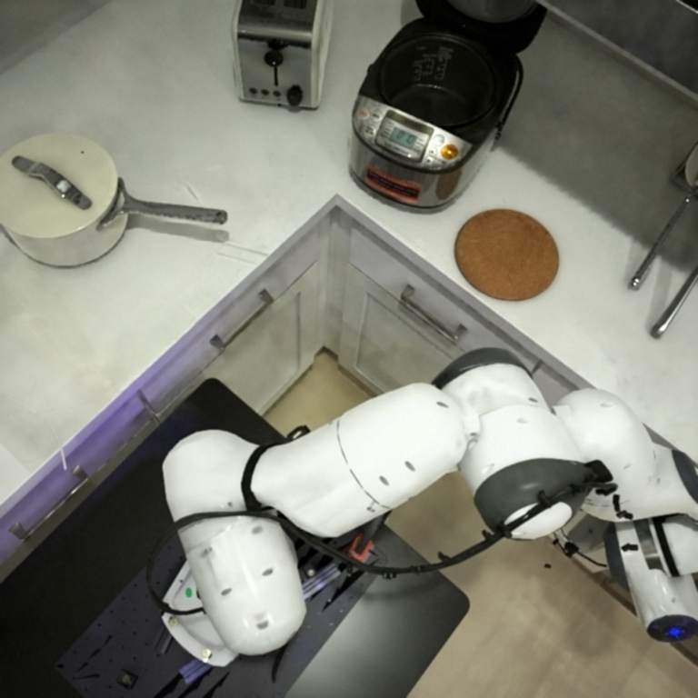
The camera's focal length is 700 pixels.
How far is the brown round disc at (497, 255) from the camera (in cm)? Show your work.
Physical size ≈ 18.7 cm
Endpoints: (454, 255), (558, 255)
Apparent size = 558 - 454 = 104 px
Distance from the camera = focal length × physical size / apparent size = 700 × 18.7 / 104 = 125.9 cm
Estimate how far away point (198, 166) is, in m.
1.276
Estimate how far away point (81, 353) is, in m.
1.120
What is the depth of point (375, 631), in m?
1.120
